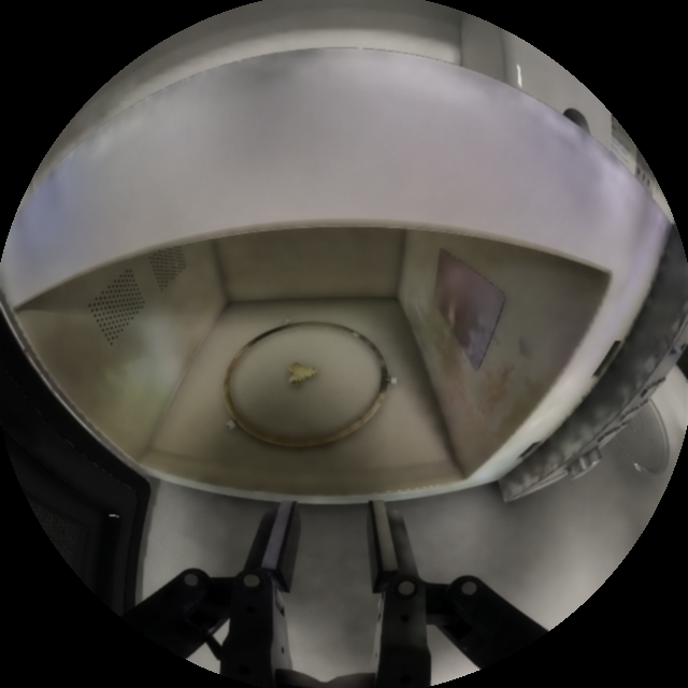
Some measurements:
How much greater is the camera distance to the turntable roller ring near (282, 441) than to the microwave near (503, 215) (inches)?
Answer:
5.8 in
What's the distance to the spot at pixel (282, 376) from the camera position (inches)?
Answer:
9.8 in
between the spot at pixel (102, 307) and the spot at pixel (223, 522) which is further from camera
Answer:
The spot at pixel (223, 522)
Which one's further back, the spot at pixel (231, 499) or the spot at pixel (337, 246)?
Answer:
The spot at pixel (337, 246)
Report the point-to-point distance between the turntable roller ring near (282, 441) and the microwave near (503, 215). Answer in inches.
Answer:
7.9 in
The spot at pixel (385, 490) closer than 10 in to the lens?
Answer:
Yes
